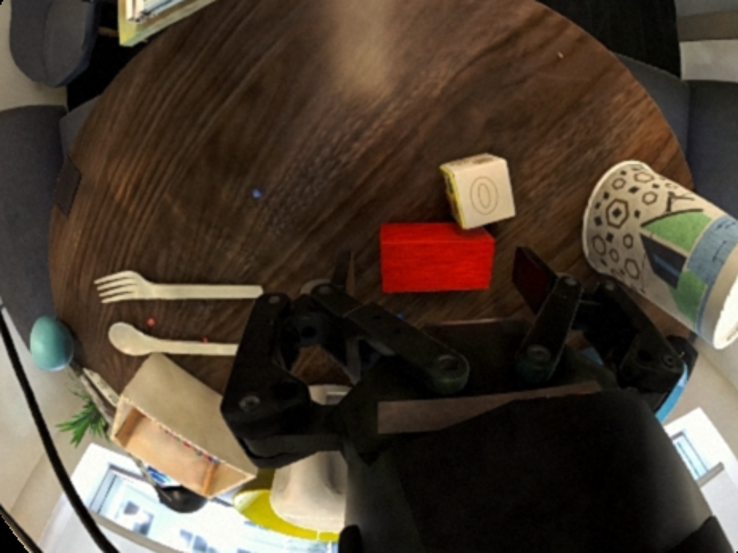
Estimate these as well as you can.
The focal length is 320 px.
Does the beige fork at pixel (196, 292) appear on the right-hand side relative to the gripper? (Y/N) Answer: N
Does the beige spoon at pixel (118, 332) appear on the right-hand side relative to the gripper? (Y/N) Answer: N
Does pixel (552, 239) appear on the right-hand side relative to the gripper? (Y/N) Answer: Y
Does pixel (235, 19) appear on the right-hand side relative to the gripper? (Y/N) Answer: N
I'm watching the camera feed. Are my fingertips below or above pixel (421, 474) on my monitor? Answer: above
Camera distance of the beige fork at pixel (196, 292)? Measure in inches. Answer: about 7.6 in
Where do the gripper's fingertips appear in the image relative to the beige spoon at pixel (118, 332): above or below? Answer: above
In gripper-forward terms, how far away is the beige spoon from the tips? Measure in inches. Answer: about 0.4 in
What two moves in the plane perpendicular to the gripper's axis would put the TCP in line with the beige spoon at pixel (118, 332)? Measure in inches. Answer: left: 10.6 in / down: 3.2 in
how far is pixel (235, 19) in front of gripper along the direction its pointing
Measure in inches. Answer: about 0.8 in
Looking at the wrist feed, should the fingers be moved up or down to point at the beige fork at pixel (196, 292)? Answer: down
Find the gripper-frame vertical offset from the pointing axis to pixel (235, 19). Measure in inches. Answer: up: 5.4 in
